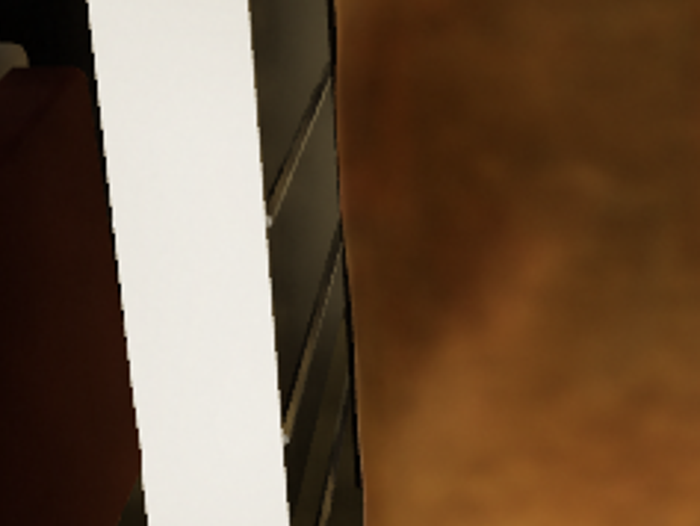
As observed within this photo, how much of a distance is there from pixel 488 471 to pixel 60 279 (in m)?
0.020

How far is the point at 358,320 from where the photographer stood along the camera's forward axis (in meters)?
0.063

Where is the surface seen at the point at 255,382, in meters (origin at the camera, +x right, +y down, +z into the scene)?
(-0.007, 0.009, 0.126)

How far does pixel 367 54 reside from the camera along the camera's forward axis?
6.1cm

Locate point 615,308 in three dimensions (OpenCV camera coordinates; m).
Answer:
(0.010, 0.002, 0.061)

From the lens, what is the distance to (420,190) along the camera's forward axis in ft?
0.201

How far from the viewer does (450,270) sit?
0.202 ft

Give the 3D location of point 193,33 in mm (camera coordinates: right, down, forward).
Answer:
(-11, -16, 117)

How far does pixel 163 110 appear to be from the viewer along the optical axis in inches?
4.70

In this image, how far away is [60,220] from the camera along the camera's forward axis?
7.0 centimetres

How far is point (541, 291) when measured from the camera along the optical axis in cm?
6.2

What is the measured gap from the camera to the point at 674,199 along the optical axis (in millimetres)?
60

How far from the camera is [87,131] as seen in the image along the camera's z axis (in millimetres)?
74
